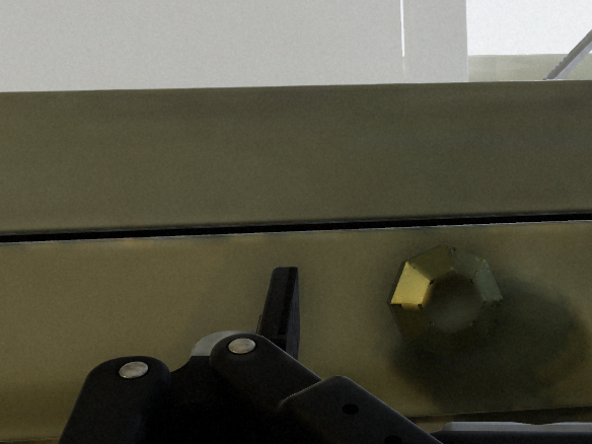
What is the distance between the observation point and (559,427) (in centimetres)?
9.2

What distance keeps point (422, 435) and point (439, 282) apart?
0.076 metres

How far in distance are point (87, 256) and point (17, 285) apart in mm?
22

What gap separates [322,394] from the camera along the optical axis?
3.57 inches

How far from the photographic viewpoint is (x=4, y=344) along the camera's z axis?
0.602 ft

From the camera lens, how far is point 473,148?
0.188 meters

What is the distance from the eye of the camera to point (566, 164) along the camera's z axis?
0.616 ft

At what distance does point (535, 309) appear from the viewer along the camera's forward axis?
7.27 inches

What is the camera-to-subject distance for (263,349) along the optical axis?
4.34 inches

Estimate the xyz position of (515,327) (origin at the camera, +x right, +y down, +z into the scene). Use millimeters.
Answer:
(68, 33, 184)

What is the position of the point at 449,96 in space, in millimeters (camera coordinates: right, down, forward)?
(47, -37, 189)

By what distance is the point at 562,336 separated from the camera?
0.604ft

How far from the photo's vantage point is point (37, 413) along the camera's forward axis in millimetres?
182

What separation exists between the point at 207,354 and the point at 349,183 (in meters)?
0.083

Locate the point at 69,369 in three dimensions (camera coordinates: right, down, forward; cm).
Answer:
(-6.6, 4.4, 18.3)
